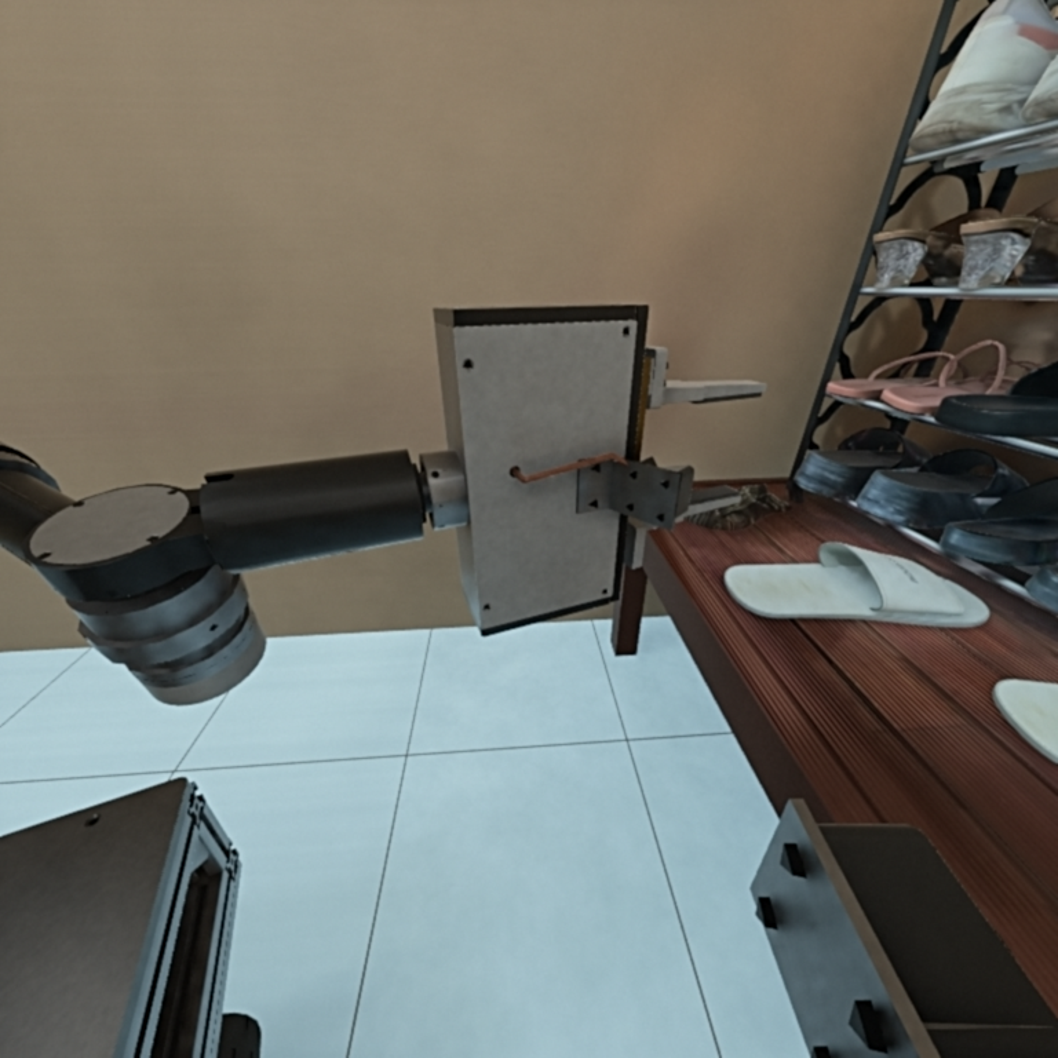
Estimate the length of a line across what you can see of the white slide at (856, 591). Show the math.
Real size ≈ 8.7 cm
Opposite edges: (855, 618), (859, 548)
Size in pixels = √((859 − 855)² + (618 − 548)²) = 70 px
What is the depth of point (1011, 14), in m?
0.432
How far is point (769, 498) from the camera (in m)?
0.732
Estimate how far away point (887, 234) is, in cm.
54.7
